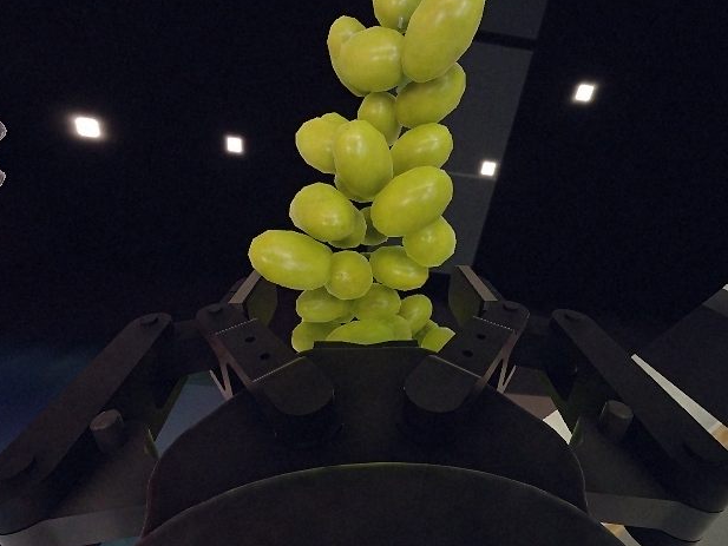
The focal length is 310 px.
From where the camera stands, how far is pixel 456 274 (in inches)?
5.57

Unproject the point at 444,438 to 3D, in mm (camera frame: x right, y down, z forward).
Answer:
(16, 32, 60)

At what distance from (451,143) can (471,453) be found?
10.6cm

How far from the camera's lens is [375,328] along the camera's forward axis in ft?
0.42

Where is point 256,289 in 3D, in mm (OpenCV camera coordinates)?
(-43, 7, 123)

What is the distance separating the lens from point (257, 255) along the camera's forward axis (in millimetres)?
105

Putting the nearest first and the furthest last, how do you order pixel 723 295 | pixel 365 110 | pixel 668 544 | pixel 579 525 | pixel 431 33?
pixel 579 525, pixel 668 544, pixel 431 33, pixel 365 110, pixel 723 295

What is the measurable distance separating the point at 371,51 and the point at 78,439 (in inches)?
5.28

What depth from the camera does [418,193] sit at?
0.10 meters

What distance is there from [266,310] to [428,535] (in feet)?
0.40

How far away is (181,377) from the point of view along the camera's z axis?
4.11 inches

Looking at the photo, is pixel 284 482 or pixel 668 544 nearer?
pixel 284 482

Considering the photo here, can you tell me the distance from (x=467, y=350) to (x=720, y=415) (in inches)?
25.43

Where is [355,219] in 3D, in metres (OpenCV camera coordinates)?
(-0.003, -0.022, 0.130)

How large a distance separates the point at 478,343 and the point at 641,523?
0.146 feet

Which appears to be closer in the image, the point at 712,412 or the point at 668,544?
the point at 668,544

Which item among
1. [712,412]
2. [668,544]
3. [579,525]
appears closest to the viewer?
[579,525]

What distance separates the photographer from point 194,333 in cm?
10.2

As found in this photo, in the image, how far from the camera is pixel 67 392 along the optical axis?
72 millimetres

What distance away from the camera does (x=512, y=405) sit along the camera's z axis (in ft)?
0.23

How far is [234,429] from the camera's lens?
2.51 inches

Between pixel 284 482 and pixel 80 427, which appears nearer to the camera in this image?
pixel 284 482
